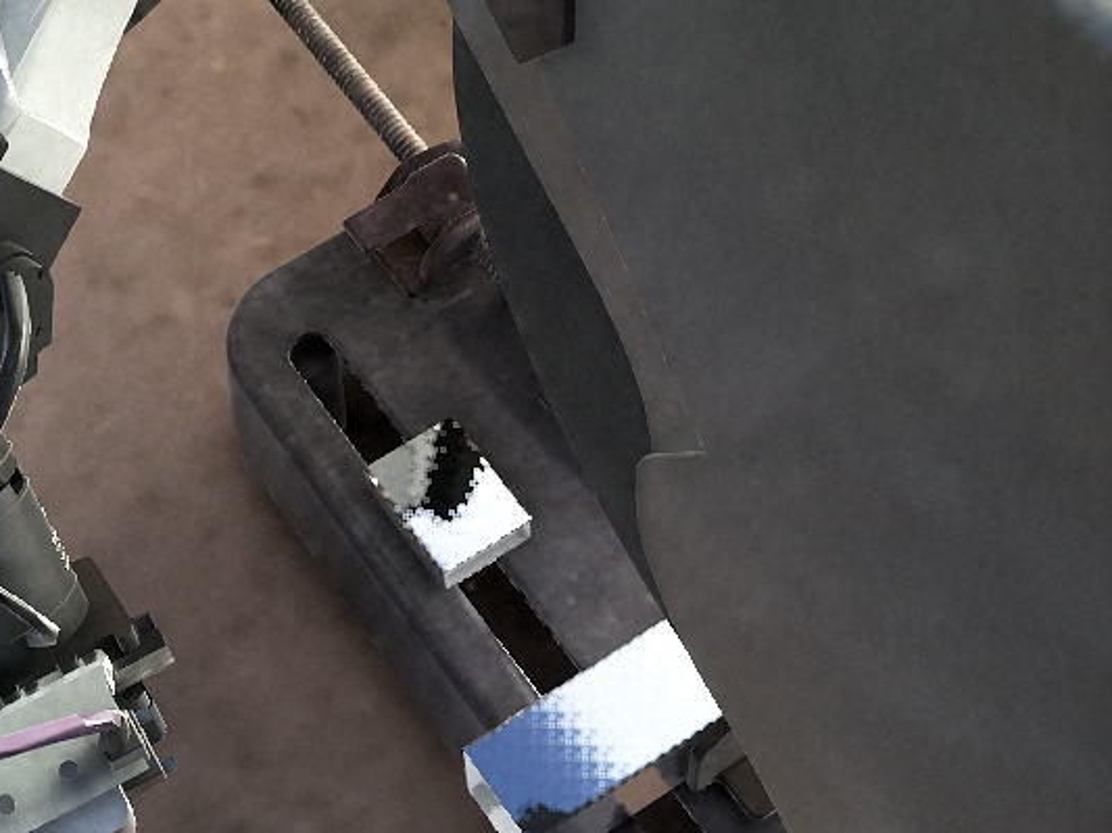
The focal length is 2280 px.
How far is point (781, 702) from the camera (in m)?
0.45
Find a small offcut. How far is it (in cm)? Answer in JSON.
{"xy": [445, 487], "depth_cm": 79.5}
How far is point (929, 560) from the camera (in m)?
0.35
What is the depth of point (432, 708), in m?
0.82
